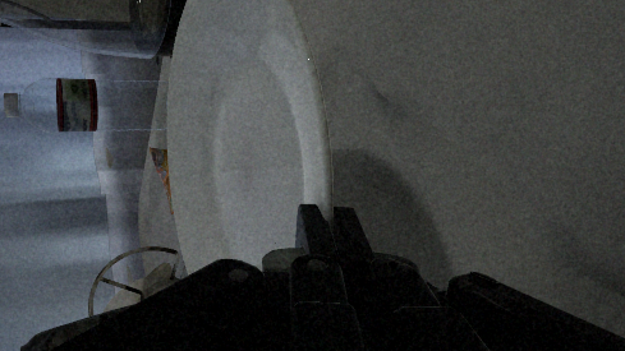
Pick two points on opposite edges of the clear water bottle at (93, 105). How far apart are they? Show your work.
Real span ≈ 6.2 cm
Endpoints: (93, 79), (93, 131)
Span in the image = 131 − 79 = 52 px
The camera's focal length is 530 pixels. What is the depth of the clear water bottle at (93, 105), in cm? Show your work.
Distance = focal length × real span / span in the image = 530 × 6.2 / 52 = 63.2 cm
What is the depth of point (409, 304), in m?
0.107
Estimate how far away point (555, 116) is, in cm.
18.6
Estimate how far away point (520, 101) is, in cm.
19.9
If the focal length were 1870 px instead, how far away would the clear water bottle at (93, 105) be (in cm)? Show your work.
Distance = focal length × real span / span in the image = 1870 × 6.2 / 52 = 223.0 cm
